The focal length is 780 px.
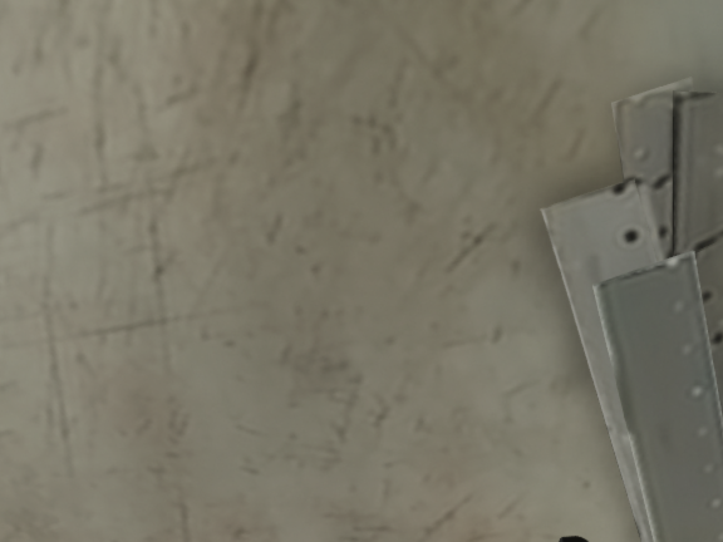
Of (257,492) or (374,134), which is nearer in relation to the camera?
(374,134)

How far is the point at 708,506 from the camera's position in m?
0.130

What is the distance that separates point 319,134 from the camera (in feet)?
0.354

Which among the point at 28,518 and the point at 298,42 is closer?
the point at 298,42

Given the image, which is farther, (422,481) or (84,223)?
(422,481)

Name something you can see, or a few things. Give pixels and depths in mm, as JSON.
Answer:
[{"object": "grey metal strip", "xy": [654, 349], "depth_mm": 117}]

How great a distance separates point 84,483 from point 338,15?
89 millimetres

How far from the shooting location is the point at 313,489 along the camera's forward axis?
5.29 inches

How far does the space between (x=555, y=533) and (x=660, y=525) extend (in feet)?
0.060

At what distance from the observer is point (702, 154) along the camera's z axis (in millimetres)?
107

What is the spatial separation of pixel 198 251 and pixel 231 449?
3.6cm

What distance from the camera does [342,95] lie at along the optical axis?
0.106m

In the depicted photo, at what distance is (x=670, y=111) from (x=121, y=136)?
0.249 feet

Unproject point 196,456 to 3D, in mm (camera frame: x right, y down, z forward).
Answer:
(-28, 31, 131)

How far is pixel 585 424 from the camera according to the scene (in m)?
0.129

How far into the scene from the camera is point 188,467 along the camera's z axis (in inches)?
5.20

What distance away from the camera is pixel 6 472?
13.2 centimetres

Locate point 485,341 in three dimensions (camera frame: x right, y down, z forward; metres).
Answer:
(0.019, 0.011, 0.122)
